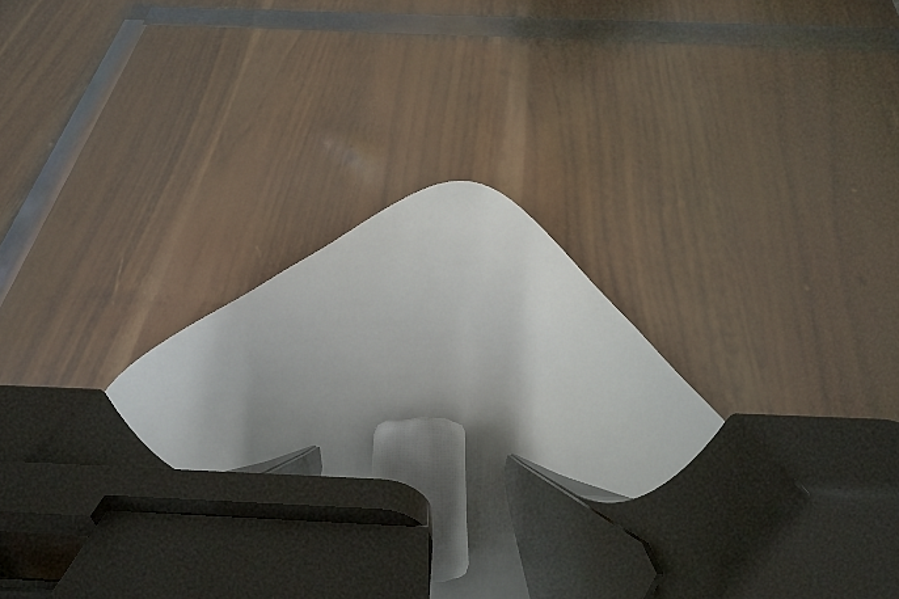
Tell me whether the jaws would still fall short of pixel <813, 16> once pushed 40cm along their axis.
no

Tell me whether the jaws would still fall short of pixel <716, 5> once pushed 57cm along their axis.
no

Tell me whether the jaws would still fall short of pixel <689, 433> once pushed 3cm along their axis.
no

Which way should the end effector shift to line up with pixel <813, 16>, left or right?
right

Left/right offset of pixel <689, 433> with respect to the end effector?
103mm to the right

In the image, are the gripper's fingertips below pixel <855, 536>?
no

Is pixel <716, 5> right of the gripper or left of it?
right

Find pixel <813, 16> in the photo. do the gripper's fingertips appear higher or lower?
lower

